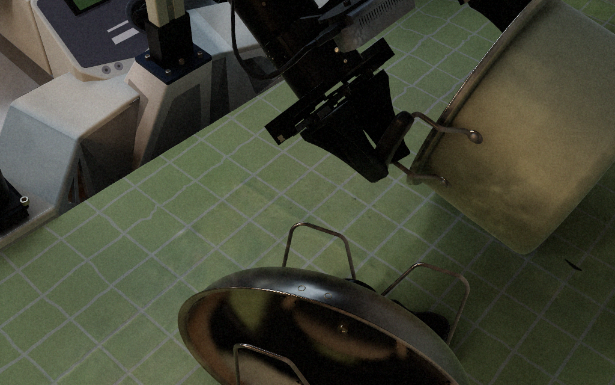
Q1. The pot at pixel [548, 82] further away than point [48, 256]? Write 1 for yes and 0 for no.
A1. 0

Q2. how far away is the dark grey rack at pixel [434, 323] from the camera in this shot
In cm, please.
A2. 62.3 cm

Q3. How far is point [542, 48] away from the dark grey rack at pixel [434, 323] in cm?
A3. 25.1 cm

